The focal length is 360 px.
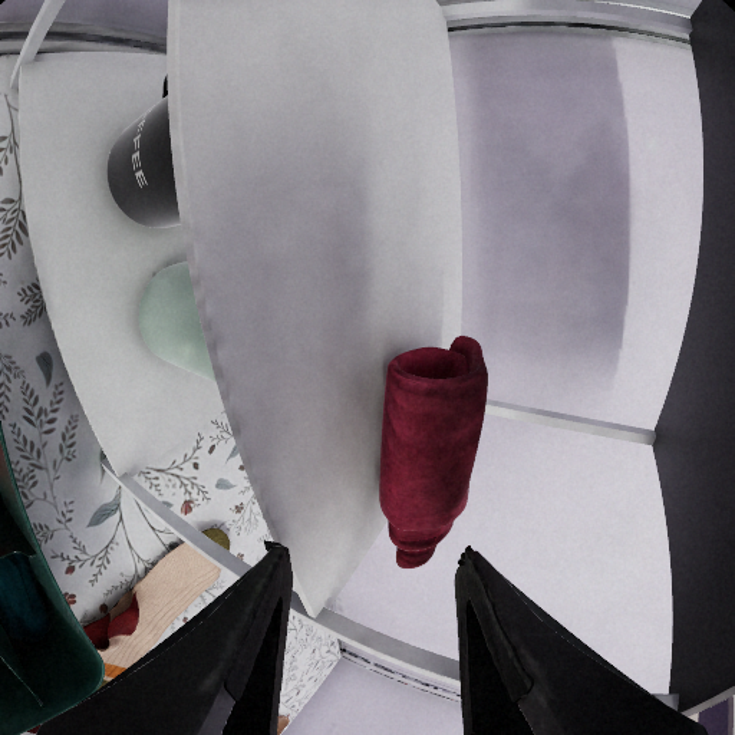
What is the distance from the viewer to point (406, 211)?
138mm

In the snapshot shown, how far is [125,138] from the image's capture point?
136 mm

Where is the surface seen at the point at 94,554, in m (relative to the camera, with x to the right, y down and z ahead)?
(-0.221, 0.151, 0.202)

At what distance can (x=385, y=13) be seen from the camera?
0.093 metres

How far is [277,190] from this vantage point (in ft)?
0.243

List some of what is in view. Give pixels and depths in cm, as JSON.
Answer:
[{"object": "dark red rolled sock", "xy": [424, 448], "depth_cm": 12.2}]

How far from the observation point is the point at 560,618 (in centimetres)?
39.8

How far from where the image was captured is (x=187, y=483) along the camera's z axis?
29.2 cm

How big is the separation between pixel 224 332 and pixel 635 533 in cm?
46.2

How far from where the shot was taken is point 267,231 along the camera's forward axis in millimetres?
75

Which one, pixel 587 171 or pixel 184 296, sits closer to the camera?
pixel 184 296

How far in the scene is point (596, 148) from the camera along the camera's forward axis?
8.43 inches

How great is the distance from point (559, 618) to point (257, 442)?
57.9 centimetres

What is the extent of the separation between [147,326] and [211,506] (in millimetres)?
212

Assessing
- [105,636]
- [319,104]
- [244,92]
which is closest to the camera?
[244,92]

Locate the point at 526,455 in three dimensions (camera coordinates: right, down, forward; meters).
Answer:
(0.168, 0.094, 0.348)

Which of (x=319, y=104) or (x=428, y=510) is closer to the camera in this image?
(x=319, y=104)

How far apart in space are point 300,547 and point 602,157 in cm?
33.4
